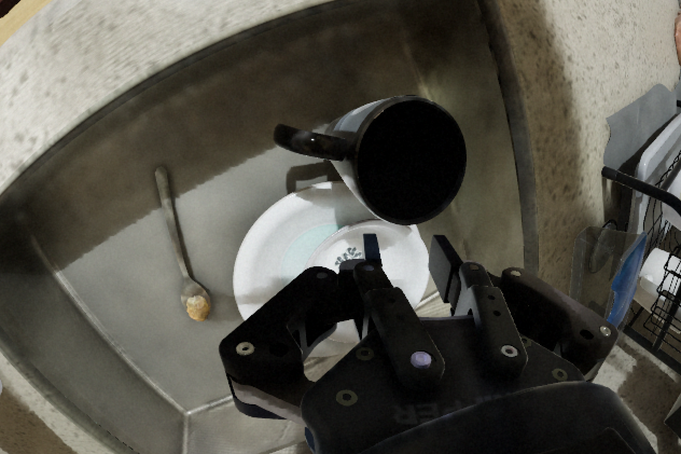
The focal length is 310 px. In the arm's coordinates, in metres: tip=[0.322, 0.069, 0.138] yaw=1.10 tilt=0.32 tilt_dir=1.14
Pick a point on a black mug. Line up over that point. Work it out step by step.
Black mug: at (379, 164)
Going straight down, the gripper lands at: (328, 186)
Offset right in the picture ≈ 0.053 m
Offset up in the picture ≈ 0.022 m
Picture right, in the arm's axes = (cos(yaw), sin(yaw)) = (cos(1.10), sin(1.10)) = (0.454, 0.891)
Picture up, in the arm's axes = (-sin(yaw), cos(yaw)) = (-0.891, 0.454)
Move = offset right × picture right + offset up × picture up = 0.053 × (0.454, 0.891) + 0.022 × (-0.891, 0.454) = (0.004, 0.057) m
Goal = tip + move = (0.322, 0.069) + (0.004, 0.057) = (0.326, 0.126) m
Distance to move = √(0.004² + 0.057²) = 0.057 m
Lined up to begin with (within 0.02 m)? 0.057 ≥ 0.02, so no
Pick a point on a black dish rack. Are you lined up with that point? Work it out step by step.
Black dish rack: at (672, 201)
Going straight down, the gripper lands at: (328, 186)
Offset right in the picture ≈ 0.310 m
Offset up in the picture ≈ 0.035 m (as if seen from straight overhead; perspective puts the point's pixel below the landing spot)
Picture right, in the arm's axes = (cos(yaw), sin(yaw)) = (cos(1.10), sin(1.10)) = (0.454, 0.891)
Picture up, in the arm's axes = (-sin(yaw), cos(yaw)) = (-0.891, 0.454)
Move = offset right × picture right + offset up × picture up = 0.310 × (0.454, 0.891) + 0.035 × (-0.891, 0.454) = (0.110, 0.292) m
Goal = tip + move = (0.322, 0.069) + (0.110, 0.292) = (0.432, 0.361) m
Distance to move = √(0.110² + 0.292²) = 0.312 m
Lined up (within 0.02 m)? 0.312 ≥ 0.02, so no
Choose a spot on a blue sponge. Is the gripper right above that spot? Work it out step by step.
Blue sponge: at (626, 284)
Going straight down, the gripper lands at: (328, 186)
Offset right in the picture ≈ 0.268 m
Offset up in the picture ≈ -0.060 m
Picture right, in the arm's axes = (cos(yaw), sin(yaw)) = (cos(1.10), sin(1.10)) = (0.454, 0.891)
Picture up, in the arm's axes = (-sin(yaw), cos(yaw)) = (-0.891, 0.454)
Move = offset right × picture right + offset up × picture up = 0.268 × (0.454, 0.891) + (-0.060) × (-0.891, 0.454) = (0.175, 0.212) m
Goal = tip + move = (0.322, 0.069) + (0.175, 0.212) = (0.497, 0.281) m
Distance to move = √(0.175² + 0.212²) = 0.275 m
Lined up (within 0.02 m)? 0.275 ≥ 0.02, so no
